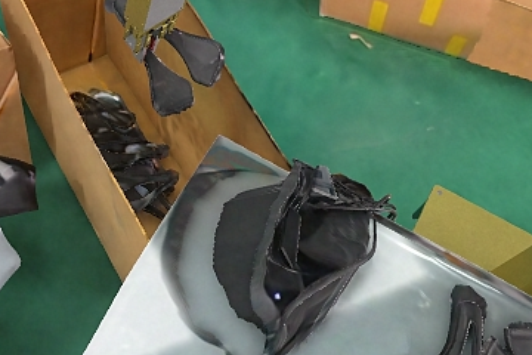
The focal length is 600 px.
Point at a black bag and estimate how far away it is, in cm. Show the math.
Location: (282, 246)
Edges: (223, 209), (338, 297)
Apparent span = √((338 − 223)² + (297 − 209)²) = 145 px
Actual span ≈ 20.1 cm
Distance from the camera = focal length × actual span / apparent span = 600 × 20.1 / 145 = 83.2 cm
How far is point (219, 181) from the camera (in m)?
0.89
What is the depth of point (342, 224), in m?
0.84
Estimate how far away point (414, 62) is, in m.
2.02
